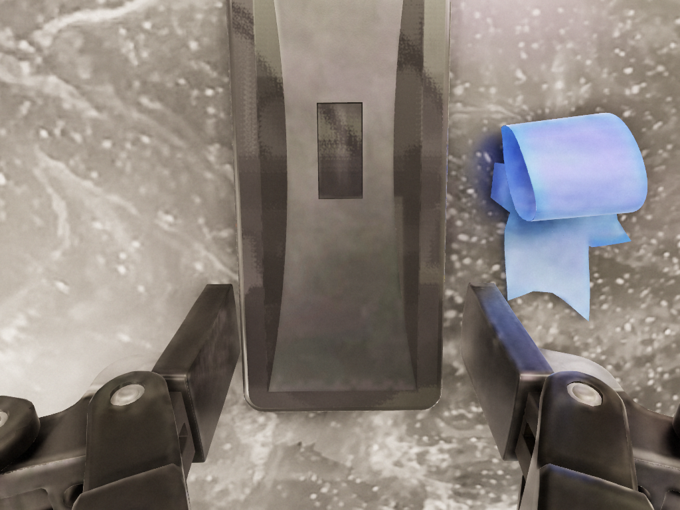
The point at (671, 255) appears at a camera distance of 5 in.
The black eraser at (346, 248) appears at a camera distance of 4 in.
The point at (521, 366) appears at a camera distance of 3 in.
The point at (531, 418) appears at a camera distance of 3 in.
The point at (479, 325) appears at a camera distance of 4 in.
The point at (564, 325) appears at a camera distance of 5 in.
